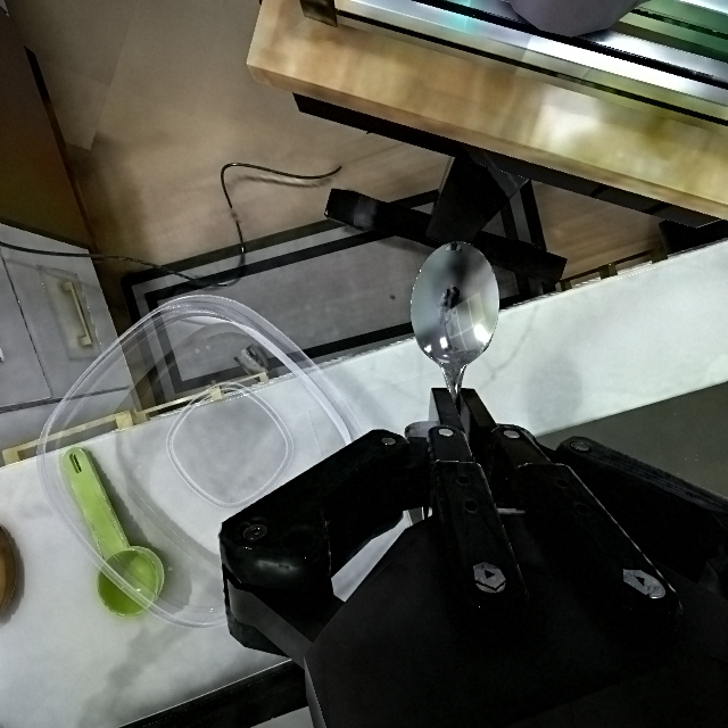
Along the viewing direction, how far away is the silver spoon seen at column 437, row 305? Give it in millimeters. Answer: 170
Along the viewing direction, how far away is point column 724, row 639? Give it in millimeters. Answer: 66
Along the viewing direction, how far away is point column 647, row 494? Give it in millimeters. Answer: 102
Along the viewing direction, how far away is point column 158, row 11? Give it in millimeters. Answer: 1160
Along the viewing direction, how far away is point column 499, row 14? Give it in millimeters. Answer: 393
Along the viewing direction, how far away is point column 286, row 143? Give it in millimeters. Answer: 1165
Along the viewing direction, how far away is point column 264, row 120? Give it in millimeters. Answer: 1164
